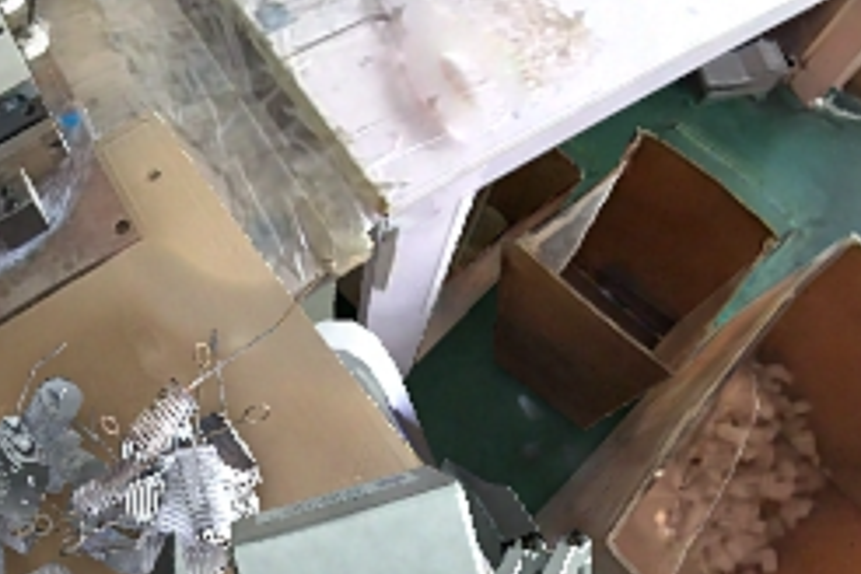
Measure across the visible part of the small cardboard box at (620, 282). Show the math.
Actual size ≈ 23.9 cm
Endpoints: (540, 220), (699, 342)
Size in the image = √((699 - 540)² + (342 - 220)²) = 200 px
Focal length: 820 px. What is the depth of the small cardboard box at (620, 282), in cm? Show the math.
Depth = focal length × actual size / size in the image = 820 × 23.9 / 200 = 98.0 cm
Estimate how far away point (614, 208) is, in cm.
117.0
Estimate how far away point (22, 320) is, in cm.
47.8
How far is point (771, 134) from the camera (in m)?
1.463
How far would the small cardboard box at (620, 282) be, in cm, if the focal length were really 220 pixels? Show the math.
Depth = focal length × actual size / size in the image = 220 × 23.9 / 200 = 26.3 cm
